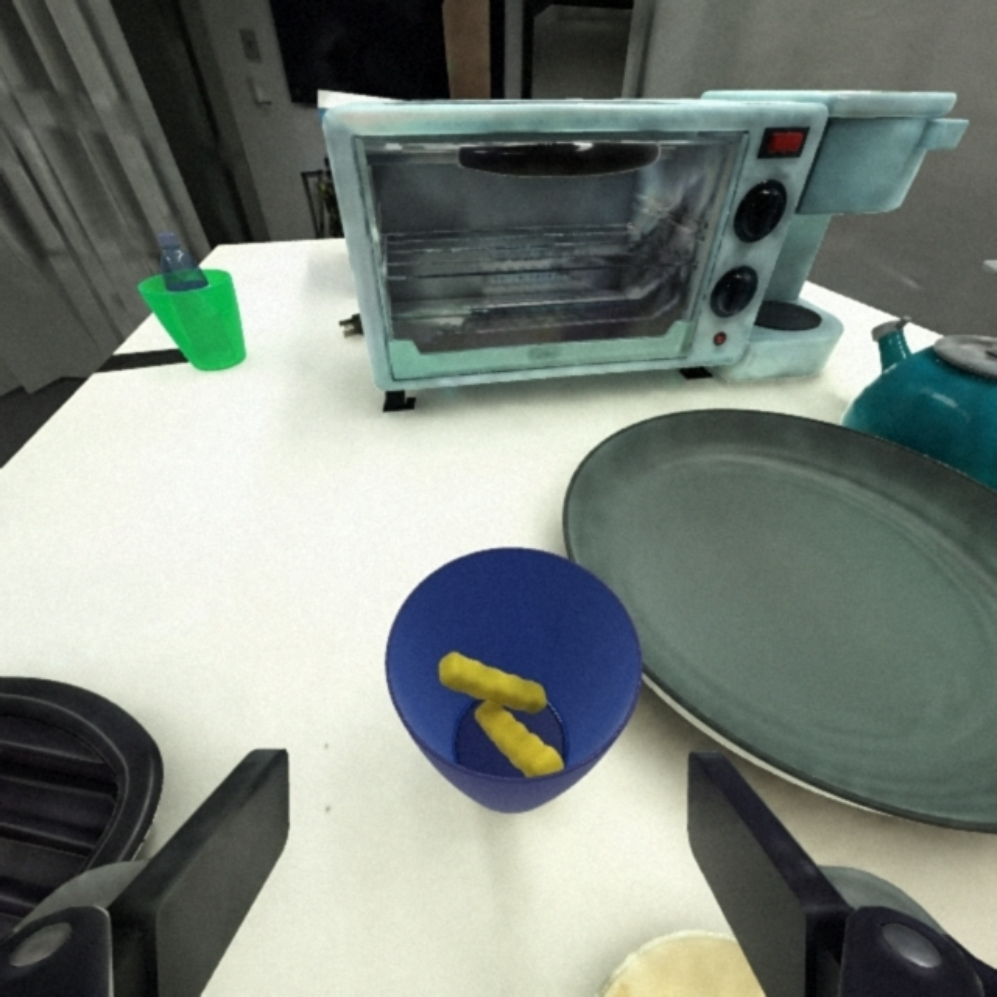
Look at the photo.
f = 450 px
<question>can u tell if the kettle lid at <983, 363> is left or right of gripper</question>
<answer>right</answer>
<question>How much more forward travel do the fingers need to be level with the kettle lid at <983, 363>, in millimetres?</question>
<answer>180 mm</answer>
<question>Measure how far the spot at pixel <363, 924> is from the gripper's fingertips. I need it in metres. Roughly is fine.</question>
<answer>0.10 m</answer>
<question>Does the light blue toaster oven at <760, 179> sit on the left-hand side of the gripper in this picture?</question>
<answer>no</answer>
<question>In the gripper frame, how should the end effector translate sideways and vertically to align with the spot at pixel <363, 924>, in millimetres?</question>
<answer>left by 42 mm and down by 81 mm</answer>
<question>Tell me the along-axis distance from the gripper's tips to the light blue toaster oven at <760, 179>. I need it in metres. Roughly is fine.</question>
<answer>0.21 m</answer>
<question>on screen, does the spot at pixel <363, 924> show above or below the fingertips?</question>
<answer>below</answer>
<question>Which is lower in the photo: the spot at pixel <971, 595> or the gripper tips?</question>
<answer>the gripper tips</answer>
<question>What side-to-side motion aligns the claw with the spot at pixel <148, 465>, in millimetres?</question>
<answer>left by 262 mm</answer>
